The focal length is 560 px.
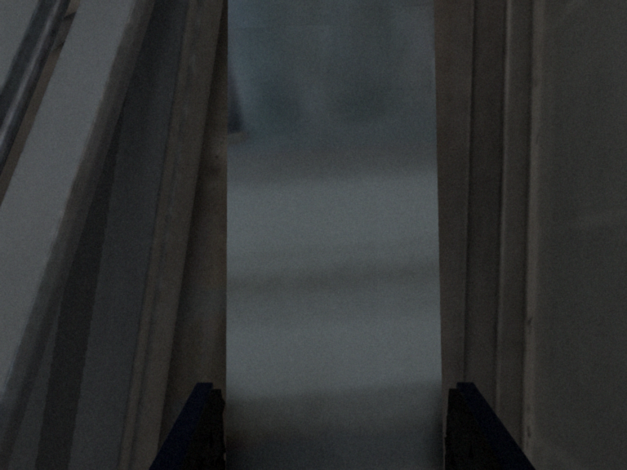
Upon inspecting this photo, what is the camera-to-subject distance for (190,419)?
0.360ft

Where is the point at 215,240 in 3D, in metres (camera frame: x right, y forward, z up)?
(-0.061, 0.351, -0.003)

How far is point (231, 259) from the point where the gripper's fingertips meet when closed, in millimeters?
47

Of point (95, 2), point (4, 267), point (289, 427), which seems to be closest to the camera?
point (289, 427)

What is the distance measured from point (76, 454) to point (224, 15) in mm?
268

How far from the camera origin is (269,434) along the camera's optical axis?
12.9 centimetres

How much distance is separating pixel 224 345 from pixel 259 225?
0.757 feet

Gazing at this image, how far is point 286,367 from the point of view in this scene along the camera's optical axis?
0.130 meters

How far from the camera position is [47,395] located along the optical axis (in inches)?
10.86

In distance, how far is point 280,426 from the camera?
0.423 feet

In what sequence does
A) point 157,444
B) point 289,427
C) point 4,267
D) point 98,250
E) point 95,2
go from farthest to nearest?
point 157,444, point 98,250, point 95,2, point 4,267, point 289,427

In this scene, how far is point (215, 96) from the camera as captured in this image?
1.171 feet

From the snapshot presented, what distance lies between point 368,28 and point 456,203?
0.765 ft

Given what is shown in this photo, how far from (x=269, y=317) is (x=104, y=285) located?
17.5 centimetres

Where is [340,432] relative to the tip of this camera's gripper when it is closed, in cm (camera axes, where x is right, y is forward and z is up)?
(0.1, 0.1, 0.1)

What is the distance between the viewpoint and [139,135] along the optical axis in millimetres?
284

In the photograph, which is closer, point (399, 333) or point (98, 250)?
point (399, 333)

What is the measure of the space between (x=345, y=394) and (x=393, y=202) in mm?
46

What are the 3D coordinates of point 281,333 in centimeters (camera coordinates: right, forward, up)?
(-0.7, 13.0, -2.3)

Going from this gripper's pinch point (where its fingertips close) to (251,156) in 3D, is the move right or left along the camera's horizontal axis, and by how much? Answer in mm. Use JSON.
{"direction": "left", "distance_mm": 19}

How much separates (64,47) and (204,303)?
18.4 centimetres

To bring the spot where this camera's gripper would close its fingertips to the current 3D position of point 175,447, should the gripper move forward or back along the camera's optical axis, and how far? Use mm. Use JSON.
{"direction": "back", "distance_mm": 27}

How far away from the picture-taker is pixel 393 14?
135 millimetres

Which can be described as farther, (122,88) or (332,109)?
(122,88)

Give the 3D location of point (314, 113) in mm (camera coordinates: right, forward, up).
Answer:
(0, 133, 29)

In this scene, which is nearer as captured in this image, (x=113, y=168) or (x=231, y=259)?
(x=231, y=259)

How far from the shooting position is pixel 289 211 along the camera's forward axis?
132 millimetres
